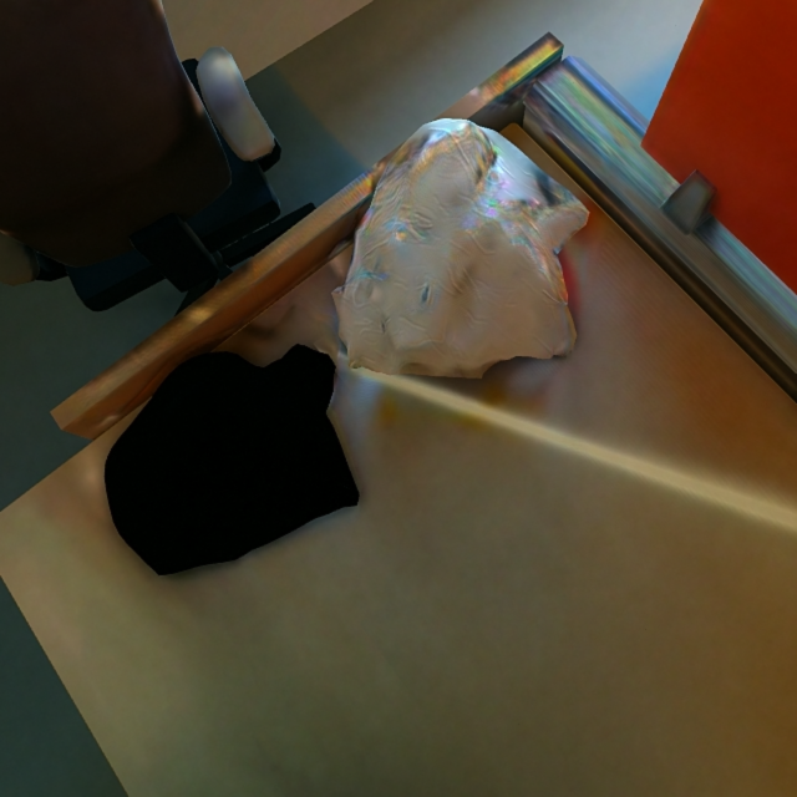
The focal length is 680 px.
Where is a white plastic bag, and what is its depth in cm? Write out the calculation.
Position in the image: (416, 287)
Edges: (447, 377), (473, 123)
Size in the image = sqrt((473 - 447)**2 + (377 - 123)**2) = 255 px
Actual size ~ 30.3 cm
Distance = focal length * actual size / size in the image = 680 * 30.3 / 255 = 80.8 cm
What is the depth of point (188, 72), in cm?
135.1
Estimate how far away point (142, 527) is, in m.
0.864
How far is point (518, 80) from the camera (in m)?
0.904
